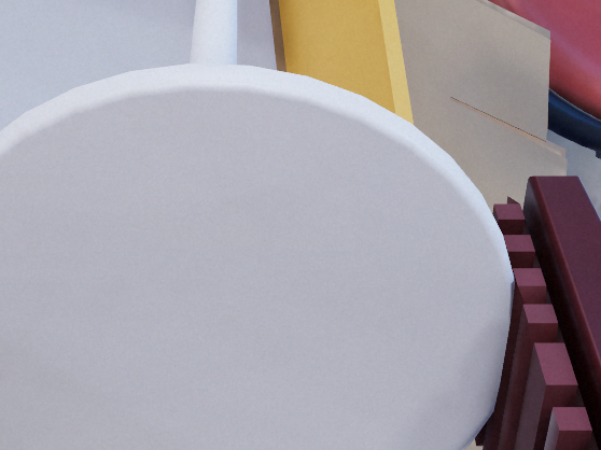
Input: Is the white pizza saver at pixel 340,290 nearer to the camera than the point at 526,124, or the other way round?
Output: the white pizza saver at pixel 340,290
Input: Find the distance between the point at 66,251 and the camera.
Output: 0.084 m
Input: Q: distance between the white pizza saver at pixel 340,290 and the point at 66,251?
Output: 0.019 m
Input: Say the depth of the point at 24,155.
Output: 0.080 m
Input: How distant is the point at 24,155 from the point at 455,425?
Output: 0.039 m
Input: Depth estimate for the point at 357,226, please.
Output: 0.084 m
Input: I'd like the distance from the camera to the point at 455,425.
Output: 0.095 m
